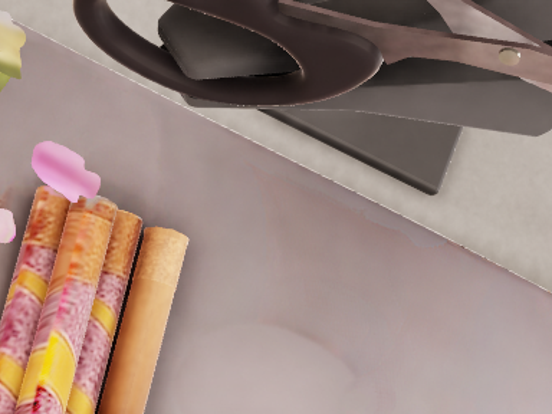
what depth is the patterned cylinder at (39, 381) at 60 cm
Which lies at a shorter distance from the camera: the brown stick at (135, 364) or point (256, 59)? Point (256, 59)
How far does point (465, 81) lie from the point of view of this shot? 30 cm
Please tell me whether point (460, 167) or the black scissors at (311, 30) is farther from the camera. Point (460, 167)
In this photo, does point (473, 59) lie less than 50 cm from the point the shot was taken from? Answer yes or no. Yes
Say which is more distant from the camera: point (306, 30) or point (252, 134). Point (252, 134)
